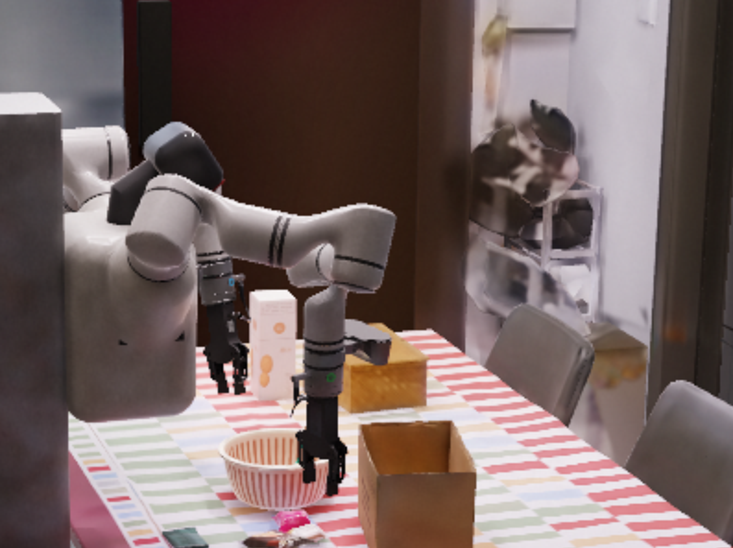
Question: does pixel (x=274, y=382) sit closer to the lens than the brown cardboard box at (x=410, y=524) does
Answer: no

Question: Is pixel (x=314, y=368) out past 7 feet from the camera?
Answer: yes

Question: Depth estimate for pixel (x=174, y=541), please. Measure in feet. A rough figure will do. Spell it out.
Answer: ten feet

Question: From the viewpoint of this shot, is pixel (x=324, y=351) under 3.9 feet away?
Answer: no

